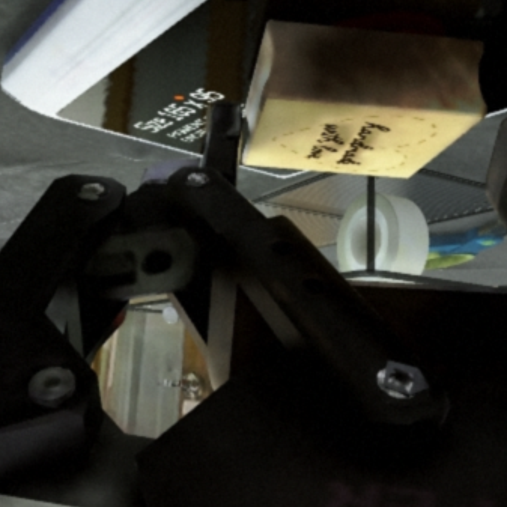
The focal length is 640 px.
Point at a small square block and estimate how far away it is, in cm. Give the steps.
Position in the image: (357, 115)
Endpoints: (250, 90), (487, 110)
Size in pixels = sqrt((487 - 250)**2 + (110 - 90)**2) = 238 px
Physical size ~ 5.8 cm
Depth = focal length * physical size / size in pixels = 640 * 5.8 / 238 = 15.6 cm
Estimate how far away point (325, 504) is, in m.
0.067
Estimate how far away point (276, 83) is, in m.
0.136
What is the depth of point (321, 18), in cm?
14.7
